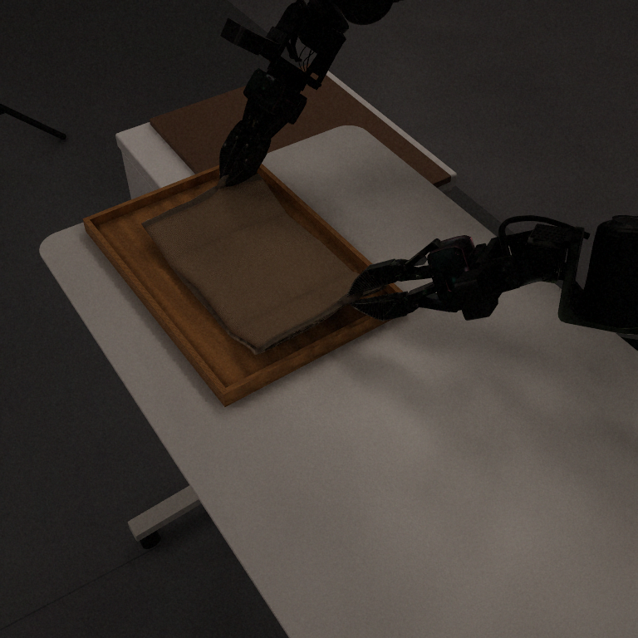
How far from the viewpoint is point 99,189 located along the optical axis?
2.669m

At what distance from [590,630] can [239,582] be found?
101.5 cm

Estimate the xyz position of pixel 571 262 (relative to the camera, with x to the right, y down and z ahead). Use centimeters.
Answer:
(28.6, -6.5, 97.7)

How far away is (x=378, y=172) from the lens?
4.712ft

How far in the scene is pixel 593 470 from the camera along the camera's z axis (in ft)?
3.363

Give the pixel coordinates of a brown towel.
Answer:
[251,240]

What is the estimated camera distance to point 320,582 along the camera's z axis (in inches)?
36.44

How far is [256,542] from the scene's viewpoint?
95.9 cm

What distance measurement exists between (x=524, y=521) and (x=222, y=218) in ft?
2.060

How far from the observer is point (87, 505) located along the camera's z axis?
1901 millimetres

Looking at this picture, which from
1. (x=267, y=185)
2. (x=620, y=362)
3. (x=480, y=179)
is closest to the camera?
(x=620, y=362)

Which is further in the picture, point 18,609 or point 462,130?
point 462,130

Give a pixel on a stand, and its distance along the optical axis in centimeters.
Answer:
[41,125], 278.9 centimeters

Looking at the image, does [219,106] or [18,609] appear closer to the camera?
[18,609]

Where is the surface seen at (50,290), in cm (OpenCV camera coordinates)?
(-73.8, -7.9, 236.6)

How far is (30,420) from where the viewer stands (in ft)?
6.763

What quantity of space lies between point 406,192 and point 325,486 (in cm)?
57.5

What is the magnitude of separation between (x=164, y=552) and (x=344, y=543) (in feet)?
3.171

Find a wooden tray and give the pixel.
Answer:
(348, 250)

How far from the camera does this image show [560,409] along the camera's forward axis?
1.089 m
